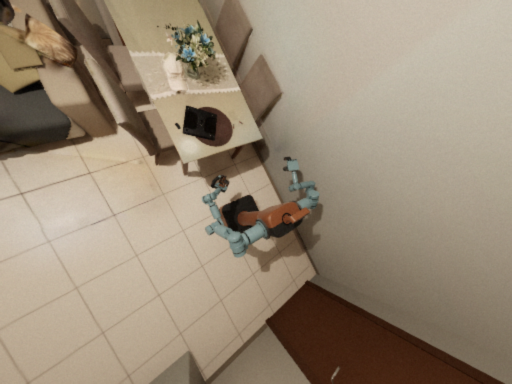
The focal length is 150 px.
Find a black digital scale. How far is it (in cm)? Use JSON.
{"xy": [199, 119], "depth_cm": 136.3}
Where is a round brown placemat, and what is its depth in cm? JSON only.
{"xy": [222, 125], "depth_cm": 146.2}
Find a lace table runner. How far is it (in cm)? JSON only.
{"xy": [220, 75], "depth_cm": 153.8}
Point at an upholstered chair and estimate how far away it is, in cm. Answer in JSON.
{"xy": [149, 130], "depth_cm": 152.3}
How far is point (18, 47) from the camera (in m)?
1.105
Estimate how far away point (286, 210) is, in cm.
113.8
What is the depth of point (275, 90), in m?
1.594
